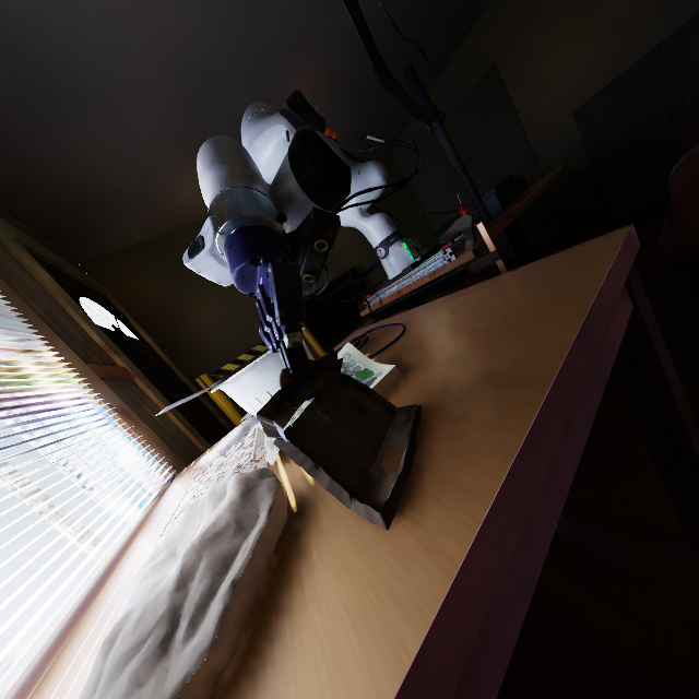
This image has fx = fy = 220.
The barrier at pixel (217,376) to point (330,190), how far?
Approximately 119.0 centimetres.
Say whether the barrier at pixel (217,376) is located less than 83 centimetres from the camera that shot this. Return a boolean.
False
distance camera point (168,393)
Approximately 147.9 centimetres.
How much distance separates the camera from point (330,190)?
Approximately 30.8 centimetres.
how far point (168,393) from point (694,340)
Approximately 264.9 centimetres.
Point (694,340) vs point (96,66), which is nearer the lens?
Point (694,340).
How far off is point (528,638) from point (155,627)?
Approximately 83.7 centimetres.
